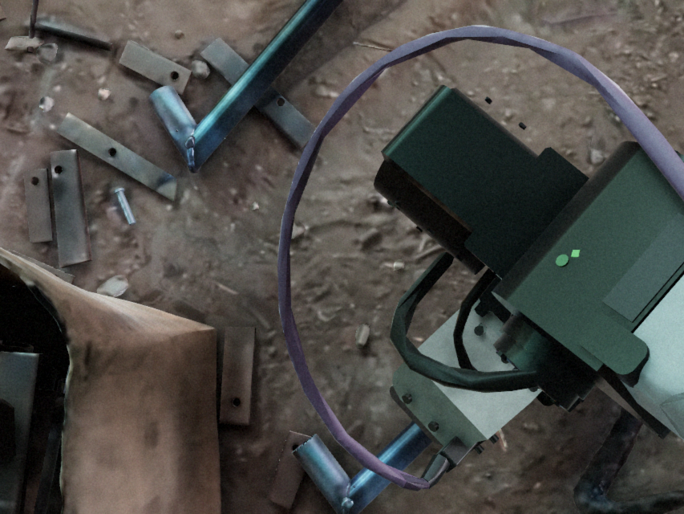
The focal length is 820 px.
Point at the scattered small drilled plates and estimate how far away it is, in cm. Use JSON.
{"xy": [69, 225], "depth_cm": 55.2}
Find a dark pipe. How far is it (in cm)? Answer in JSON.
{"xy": [282, 44], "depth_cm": 53.0}
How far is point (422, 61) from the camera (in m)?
0.55
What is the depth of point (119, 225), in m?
0.56
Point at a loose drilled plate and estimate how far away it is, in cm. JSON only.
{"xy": [142, 56], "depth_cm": 55.7}
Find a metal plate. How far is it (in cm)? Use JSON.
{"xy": [238, 383], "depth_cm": 53.9}
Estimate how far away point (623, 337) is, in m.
0.23
